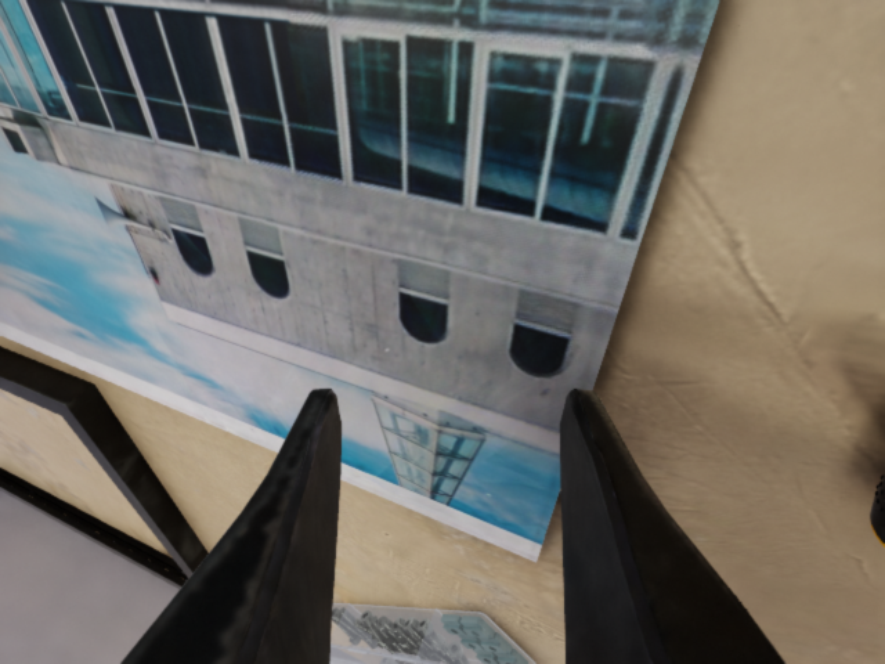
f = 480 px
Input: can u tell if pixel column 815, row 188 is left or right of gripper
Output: My answer: right.
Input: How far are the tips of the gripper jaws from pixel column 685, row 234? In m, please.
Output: It measures 0.071 m.
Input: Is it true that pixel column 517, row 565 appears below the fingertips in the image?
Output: Yes.
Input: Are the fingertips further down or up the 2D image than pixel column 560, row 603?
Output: In the 2D image, the fingertips appear further up.
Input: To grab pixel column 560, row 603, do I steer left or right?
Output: Right, judging by the image.
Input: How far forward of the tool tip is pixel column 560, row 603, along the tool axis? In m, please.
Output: Still 0.031 m.
